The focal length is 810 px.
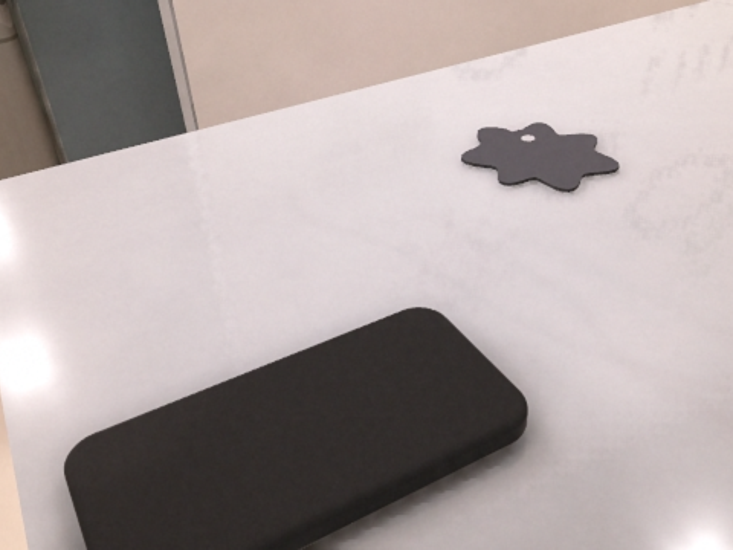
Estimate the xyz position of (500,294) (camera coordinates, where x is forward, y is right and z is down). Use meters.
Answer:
(0.369, 0.061, 0.009)

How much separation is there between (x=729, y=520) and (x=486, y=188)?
8.98 inches

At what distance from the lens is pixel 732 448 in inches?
11.38

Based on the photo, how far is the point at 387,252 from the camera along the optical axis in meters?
0.402

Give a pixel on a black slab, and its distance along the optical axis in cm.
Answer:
(205,483), 27.7 cm

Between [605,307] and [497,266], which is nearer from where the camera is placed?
[605,307]

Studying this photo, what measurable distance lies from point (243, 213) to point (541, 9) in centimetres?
134.9

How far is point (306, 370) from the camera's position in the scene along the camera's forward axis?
0.319 metres

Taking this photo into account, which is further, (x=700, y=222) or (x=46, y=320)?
(x=700, y=222)

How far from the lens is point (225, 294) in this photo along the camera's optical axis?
383 mm

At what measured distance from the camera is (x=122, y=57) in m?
1.437

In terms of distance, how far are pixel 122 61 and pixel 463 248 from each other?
120.3 cm

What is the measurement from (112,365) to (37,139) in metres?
1.273

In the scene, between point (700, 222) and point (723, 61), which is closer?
point (700, 222)

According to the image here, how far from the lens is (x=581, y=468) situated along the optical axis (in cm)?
28.7

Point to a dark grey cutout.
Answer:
(516,167)

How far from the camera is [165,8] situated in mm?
1351

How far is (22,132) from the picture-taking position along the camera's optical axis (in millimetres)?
1468

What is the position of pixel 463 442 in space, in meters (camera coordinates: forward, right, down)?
(0.284, 0.034, 0.059)
